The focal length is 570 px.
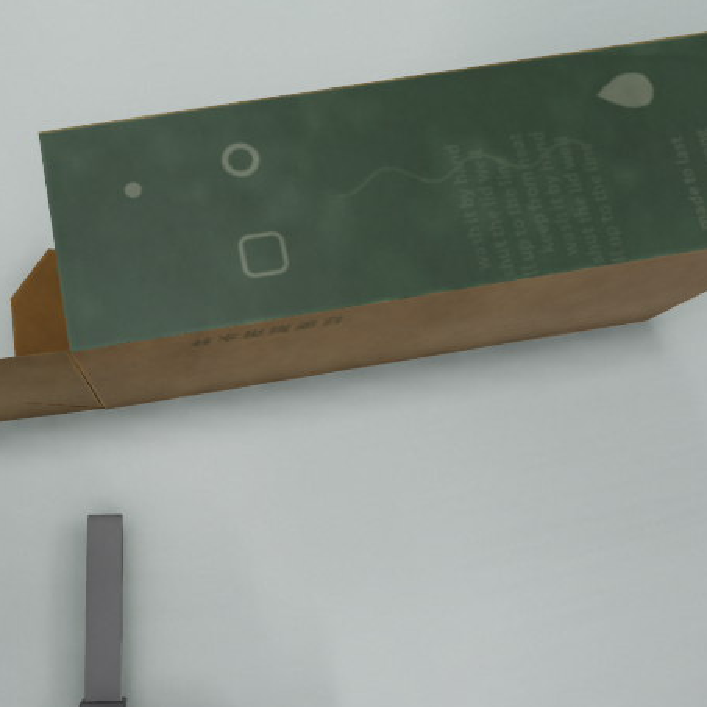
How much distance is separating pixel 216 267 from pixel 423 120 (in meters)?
0.072

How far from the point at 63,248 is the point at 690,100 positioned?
178mm

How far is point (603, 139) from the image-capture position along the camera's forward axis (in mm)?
195

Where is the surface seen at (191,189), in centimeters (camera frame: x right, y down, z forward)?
(-4.8, -4.4, 15.6)

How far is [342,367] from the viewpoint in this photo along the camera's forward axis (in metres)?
0.216

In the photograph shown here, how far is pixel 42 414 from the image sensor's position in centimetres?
18.0

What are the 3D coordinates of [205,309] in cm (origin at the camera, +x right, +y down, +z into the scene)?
(-4.2, -1.2, 14.7)

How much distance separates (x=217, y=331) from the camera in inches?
5.84

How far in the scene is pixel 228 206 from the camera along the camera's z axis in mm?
158

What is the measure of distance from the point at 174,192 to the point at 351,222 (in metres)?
0.048

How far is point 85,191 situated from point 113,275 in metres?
0.025

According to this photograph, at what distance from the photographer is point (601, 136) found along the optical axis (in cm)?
19.5

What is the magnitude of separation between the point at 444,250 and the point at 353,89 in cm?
5.2

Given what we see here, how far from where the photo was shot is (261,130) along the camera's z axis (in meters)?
0.168

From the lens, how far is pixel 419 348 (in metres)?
0.218

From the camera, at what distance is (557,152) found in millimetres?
190

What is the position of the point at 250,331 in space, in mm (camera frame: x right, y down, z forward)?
(-32, -6, 155)
